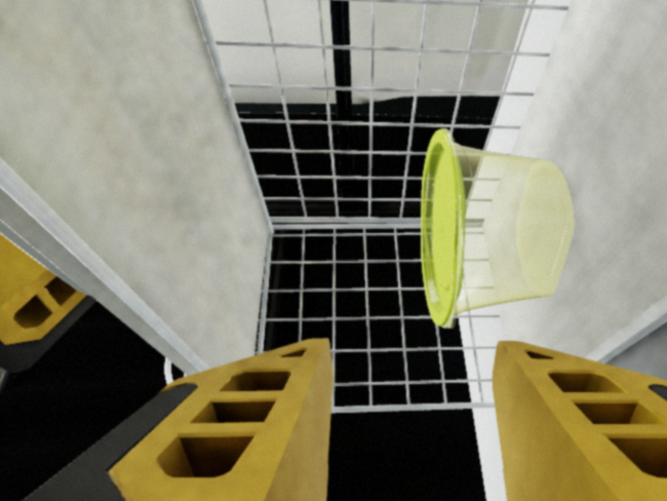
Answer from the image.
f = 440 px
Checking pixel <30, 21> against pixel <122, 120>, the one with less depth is pixel <30, 21>.
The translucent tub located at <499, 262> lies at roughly 19.9cm from the camera.
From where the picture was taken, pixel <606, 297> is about 16.9cm away.
